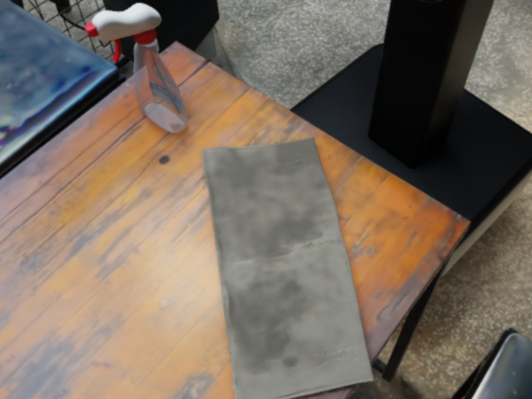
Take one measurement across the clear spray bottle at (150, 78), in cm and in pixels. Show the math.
Physical size: about 15.4 cm
Edge pixels: (135, 44), (175, 132)
Apparent size = sqrt((175 - 135)^2 + (132 - 44)^2) = 97 px
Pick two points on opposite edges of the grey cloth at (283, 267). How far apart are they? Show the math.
Physical size: about 18.5 cm
Edge pixels: (220, 280), (348, 255)
Apparent size = sqrt((348 - 220)^2 + (280 - 255)^2) = 130 px
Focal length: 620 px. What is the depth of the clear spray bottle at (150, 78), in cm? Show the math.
Distance = focal length * physical size / apparent size = 620 * 15.4 / 97 = 98.4 cm
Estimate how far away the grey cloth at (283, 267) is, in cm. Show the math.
Distance = focal length * physical size / apparent size = 620 * 18.5 / 130 = 88.2 cm
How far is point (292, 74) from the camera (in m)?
2.069
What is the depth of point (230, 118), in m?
1.024
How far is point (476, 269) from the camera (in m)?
1.721
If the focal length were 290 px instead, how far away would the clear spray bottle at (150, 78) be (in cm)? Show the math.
Distance = focal length * physical size / apparent size = 290 * 15.4 / 97 = 46.0 cm
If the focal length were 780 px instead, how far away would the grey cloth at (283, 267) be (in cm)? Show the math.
Distance = focal length * physical size / apparent size = 780 * 18.5 / 130 = 111.0 cm
